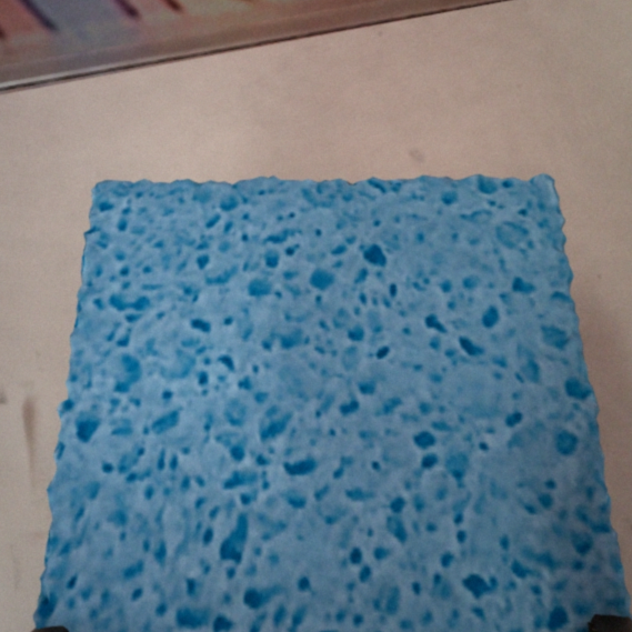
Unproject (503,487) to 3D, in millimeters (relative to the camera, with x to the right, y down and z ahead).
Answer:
(25, 22, 94)

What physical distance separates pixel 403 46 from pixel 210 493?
186 mm

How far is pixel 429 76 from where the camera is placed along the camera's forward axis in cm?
23.2

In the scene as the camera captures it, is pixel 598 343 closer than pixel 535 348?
No

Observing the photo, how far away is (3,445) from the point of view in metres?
0.178

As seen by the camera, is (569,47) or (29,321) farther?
(569,47)

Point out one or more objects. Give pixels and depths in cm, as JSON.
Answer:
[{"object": "blue cleaning sponge", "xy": [344, 503], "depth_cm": 9.4}]

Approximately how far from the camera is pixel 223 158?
21.5cm

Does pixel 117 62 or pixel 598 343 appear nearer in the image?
pixel 598 343

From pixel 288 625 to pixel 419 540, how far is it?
19 millimetres

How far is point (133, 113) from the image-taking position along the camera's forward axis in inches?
8.63

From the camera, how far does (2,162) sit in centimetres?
21.0

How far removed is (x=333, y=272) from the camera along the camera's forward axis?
10.8cm

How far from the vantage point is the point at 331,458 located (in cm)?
9.6

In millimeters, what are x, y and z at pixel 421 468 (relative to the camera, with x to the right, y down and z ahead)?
(14, 20, 95)

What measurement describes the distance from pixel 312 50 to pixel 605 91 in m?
0.096

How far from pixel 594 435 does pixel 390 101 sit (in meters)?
0.156

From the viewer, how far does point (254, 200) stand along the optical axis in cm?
11.4
